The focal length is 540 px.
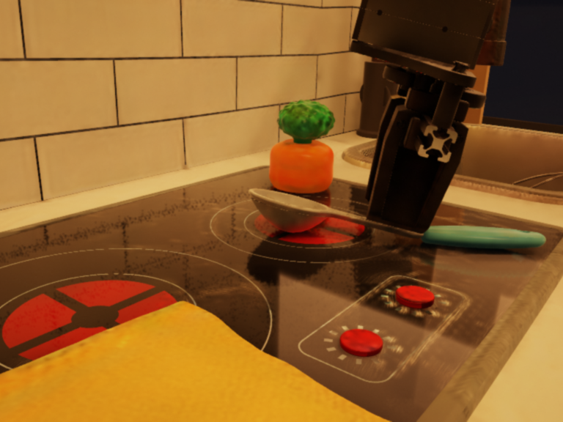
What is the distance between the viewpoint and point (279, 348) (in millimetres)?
152

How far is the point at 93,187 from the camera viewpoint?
1.010 feet

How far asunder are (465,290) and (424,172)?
0.046 metres

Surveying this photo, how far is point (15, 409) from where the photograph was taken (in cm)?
11.0

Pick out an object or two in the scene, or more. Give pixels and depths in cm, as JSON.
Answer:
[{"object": "toy carrot", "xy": [304, 174], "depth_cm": 29.3}, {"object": "grey ladle spoon", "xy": [283, 212], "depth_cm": 22.1}]

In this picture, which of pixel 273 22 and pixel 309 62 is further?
pixel 309 62

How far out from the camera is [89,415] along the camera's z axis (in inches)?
4.29

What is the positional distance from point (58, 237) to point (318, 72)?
289mm

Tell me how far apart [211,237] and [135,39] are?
14.2 centimetres

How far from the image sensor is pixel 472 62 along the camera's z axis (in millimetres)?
196

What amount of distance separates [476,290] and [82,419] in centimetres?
13.7

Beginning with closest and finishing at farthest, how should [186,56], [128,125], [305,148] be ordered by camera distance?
[305,148] → [128,125] → [186,56]

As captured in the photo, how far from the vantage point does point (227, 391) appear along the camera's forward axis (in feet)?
0.385

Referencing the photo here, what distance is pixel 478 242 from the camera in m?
0.220

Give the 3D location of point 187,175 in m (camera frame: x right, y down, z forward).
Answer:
(-0.059, -0.022, 0.344)

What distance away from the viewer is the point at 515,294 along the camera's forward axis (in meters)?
0.189

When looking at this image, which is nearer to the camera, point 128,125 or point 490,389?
point 490,389

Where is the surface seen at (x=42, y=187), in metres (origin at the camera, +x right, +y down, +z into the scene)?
(-0.124, -0.012, 0.284)
